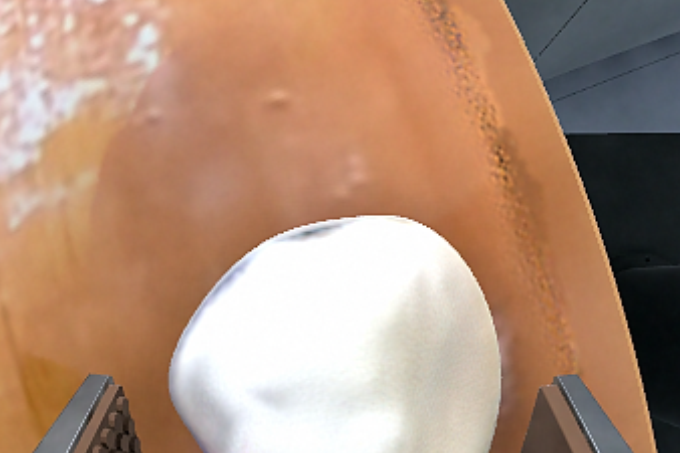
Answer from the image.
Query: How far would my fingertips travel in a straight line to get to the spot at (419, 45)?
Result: 82 mm.
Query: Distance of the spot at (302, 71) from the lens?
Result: 119 mm.
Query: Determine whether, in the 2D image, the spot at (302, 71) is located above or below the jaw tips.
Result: Above.
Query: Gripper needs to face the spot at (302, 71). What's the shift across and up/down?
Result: Left: 7 mm, up: 54 mm.
